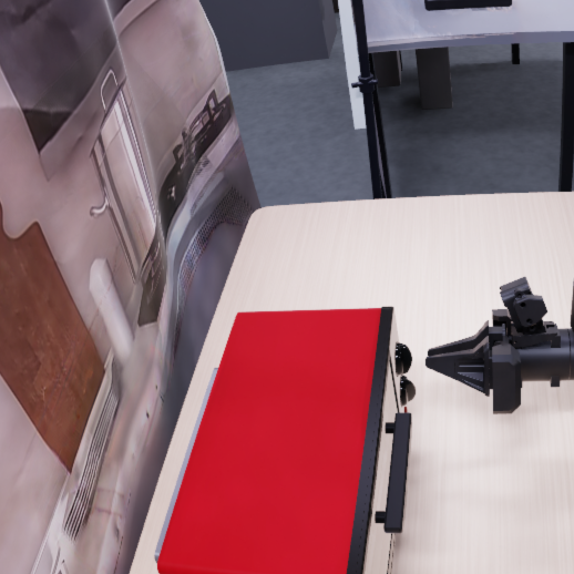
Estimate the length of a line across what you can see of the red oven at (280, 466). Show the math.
True size ≈ 21.1 cm
Edge pixels: (185, 456), (407, 481)
Size in pixels = √((407 - 185)² + (481 - 456)²) = 223 px
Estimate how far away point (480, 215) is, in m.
1.115
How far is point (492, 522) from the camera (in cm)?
70.5
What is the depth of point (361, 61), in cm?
151.4
